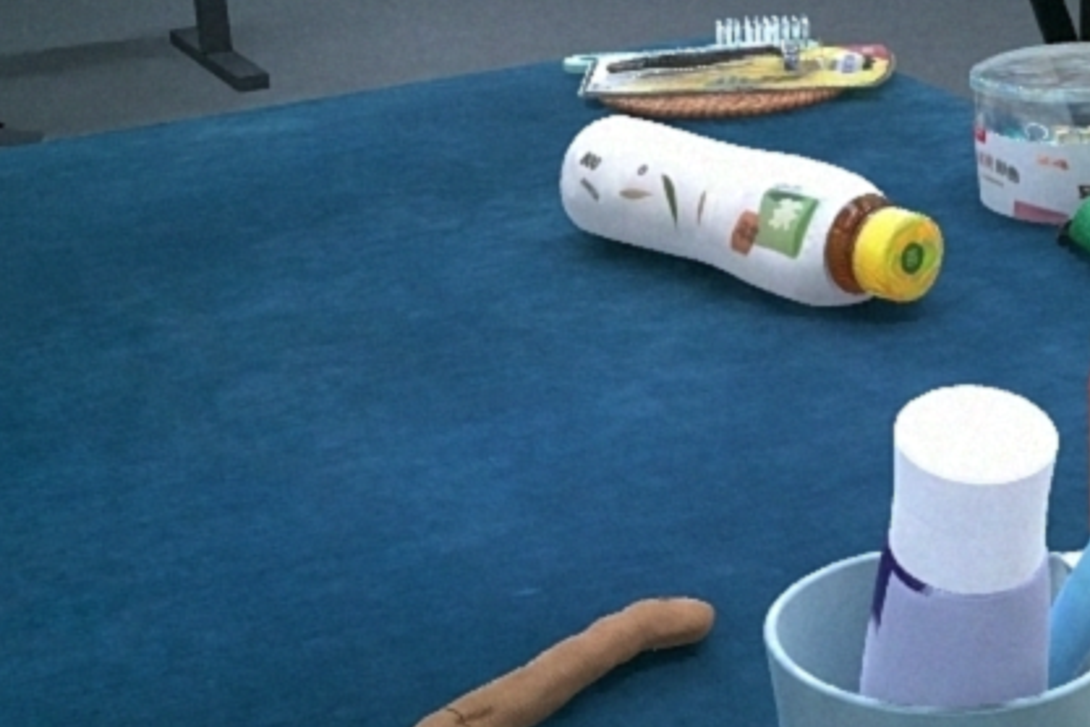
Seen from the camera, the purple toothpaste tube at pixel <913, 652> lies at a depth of 463 millimetres.
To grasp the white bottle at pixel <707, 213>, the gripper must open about 58 millimetres.
